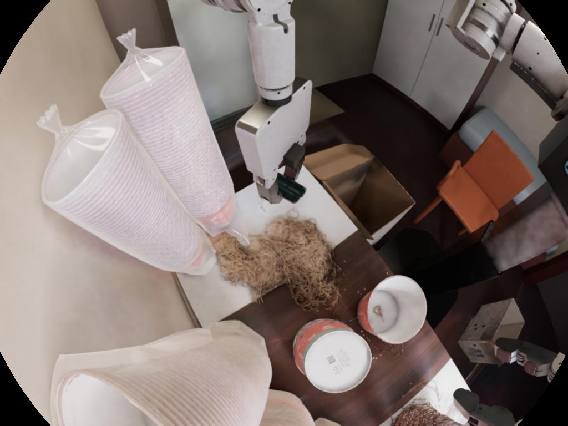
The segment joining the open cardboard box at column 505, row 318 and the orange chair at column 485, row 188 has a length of 934 millimetres.
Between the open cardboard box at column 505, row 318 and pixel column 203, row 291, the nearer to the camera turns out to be pixel column 203, row 291.
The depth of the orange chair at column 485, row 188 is 954 millimetres.
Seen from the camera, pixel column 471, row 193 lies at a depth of 964 millimetres.
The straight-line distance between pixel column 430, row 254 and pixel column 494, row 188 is 640 millimetres.
